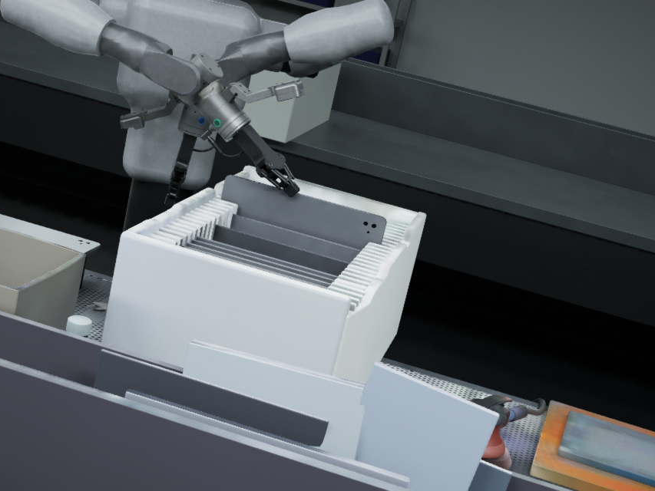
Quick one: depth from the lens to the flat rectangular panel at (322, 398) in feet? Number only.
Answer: 4.7
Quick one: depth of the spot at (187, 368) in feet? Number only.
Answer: 4.8
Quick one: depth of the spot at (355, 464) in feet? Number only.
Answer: 4.4
